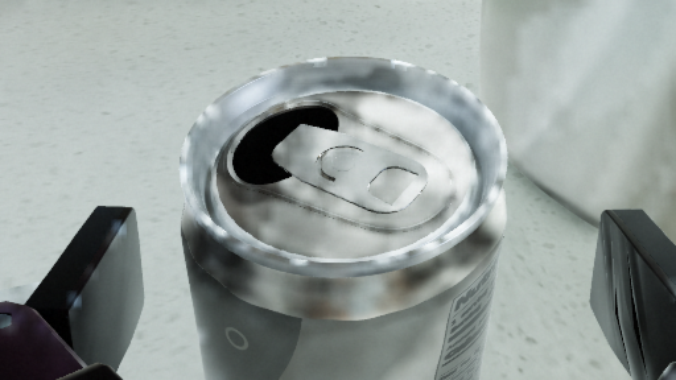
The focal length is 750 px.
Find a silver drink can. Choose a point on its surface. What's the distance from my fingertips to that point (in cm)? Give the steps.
Where the fingertips would meet: pixel (364, 224), depth ~ 15.4 cm
Silver drink can: pixel (314, 239), depth ~ 11.7 cm
Forward = object depth - fingertip depth = 11.7 - 15.4 = -3.7 cm
Right of the fingertips ~ -0.9 cm
Down from the fingertips ~ 0.1 cm
Distance = sqrt(forward**2 + right**2 + down**2) = sqrt((-3.7)**2 + (-0.9)**2 + 0.1**2) = 3.8 cm
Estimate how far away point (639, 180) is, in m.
0.288
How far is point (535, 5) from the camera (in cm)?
28.7
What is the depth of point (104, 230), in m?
0.126
